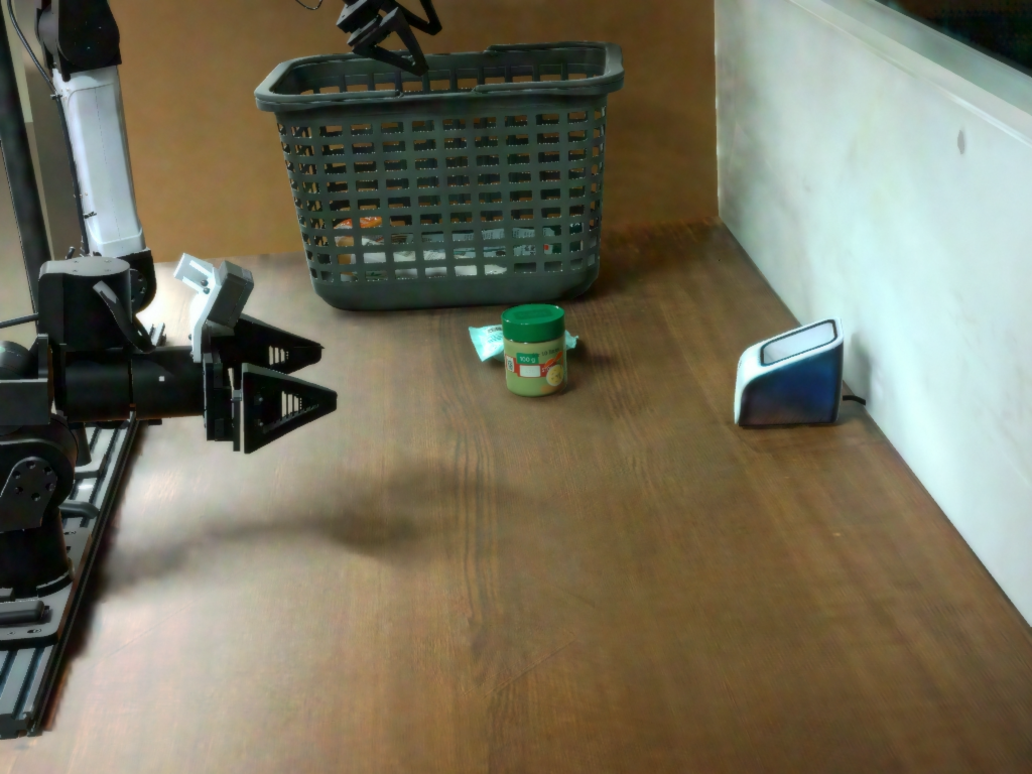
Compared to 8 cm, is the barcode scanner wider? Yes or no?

Yes

